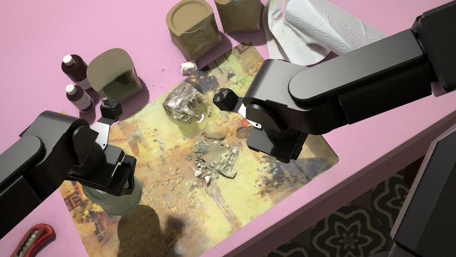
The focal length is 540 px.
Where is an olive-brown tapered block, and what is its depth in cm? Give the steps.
Pixel: (112, 83)
Opposite edges: (100, 54), (127, 98)
Size in the image = sqrt((127 - 100)**2 + (98 - 54)**2) = 52 px
Actual size ~ 10.6 cm
Depth = focal length * actual size / size in the image = 540 * 10.6 / 52 = 110.1 cm
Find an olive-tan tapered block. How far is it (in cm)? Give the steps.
Pixel: (193, 16)
Opposite edges: (176, 4), (210, 49)
Size in the image = sqrt((210 - 176)**2 + (49 - 4)**2) = 56 px
Actual size ~ 11.4 cm
Depth = focal length * actual size / size in the image = 540 * 11.4 / 56 = 109.9 cm
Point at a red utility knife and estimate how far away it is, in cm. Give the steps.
Pixel: (44, 230)
Opposite edges: (24, 234), (37, 248)
Size in the image = sqrt((37 - 24)**2 + (248 - 234)**2) = 19 px
Actual size ~ 3.8 cm
Depth = focal length * actual size / size in the image = 540 * 3.8 / 19 = 108.0 cm
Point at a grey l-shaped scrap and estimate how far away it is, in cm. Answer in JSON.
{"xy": [224, 169], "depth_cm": 100.4}
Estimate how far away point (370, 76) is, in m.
0.588
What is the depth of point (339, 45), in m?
1.005
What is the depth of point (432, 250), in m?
0.571
